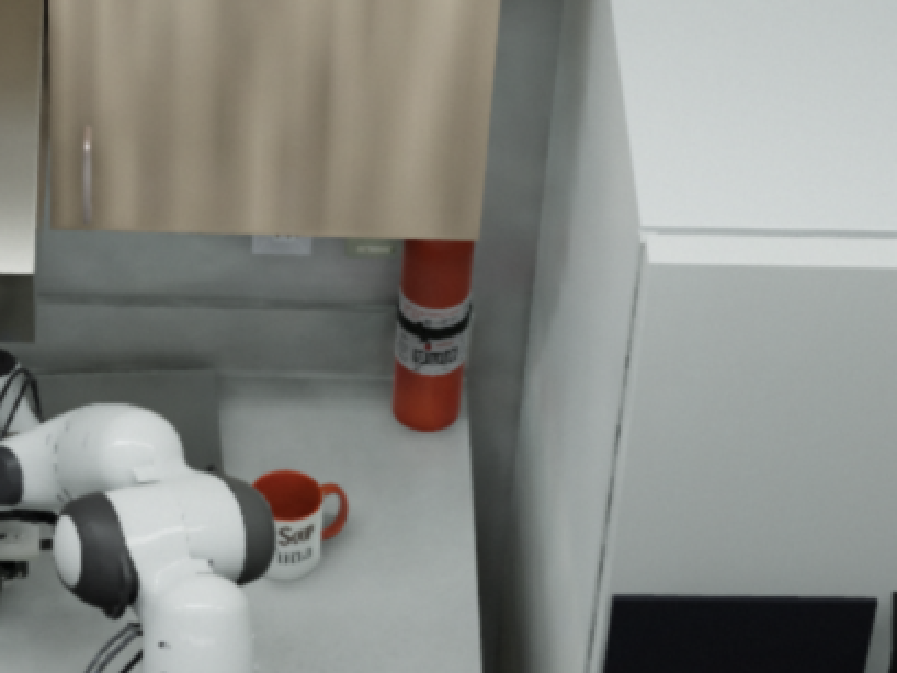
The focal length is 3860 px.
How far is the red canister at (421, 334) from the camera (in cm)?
446.7
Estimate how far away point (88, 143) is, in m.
3.90
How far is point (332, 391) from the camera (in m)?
4.58
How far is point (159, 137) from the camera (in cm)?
392.5
